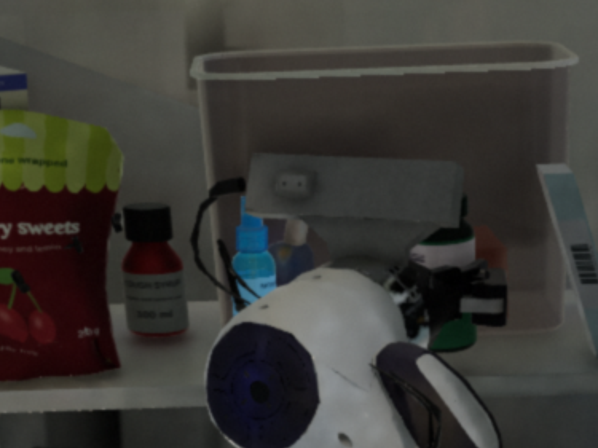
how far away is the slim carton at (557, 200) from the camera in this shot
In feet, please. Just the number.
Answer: 4.7
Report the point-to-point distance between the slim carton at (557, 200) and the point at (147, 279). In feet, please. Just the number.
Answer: 1.1
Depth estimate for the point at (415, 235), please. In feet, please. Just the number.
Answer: 4.1
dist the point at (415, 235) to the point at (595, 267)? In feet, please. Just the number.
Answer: 0.8
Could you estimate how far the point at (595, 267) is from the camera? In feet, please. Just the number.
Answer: 4.7
